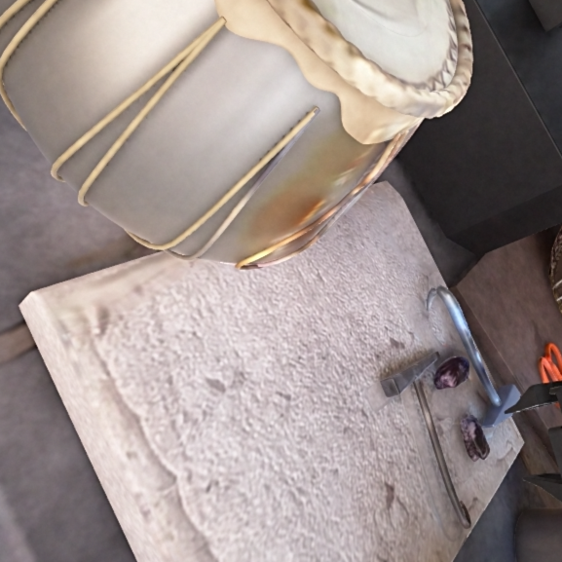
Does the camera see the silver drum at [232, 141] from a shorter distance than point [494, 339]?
yes
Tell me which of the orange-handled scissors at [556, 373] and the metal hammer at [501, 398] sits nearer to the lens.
The metal hammer is in front.
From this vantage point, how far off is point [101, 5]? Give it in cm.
Estimated at 28.8 centimetres.
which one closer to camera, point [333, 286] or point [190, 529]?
Pretty sure it's point [190, 529].
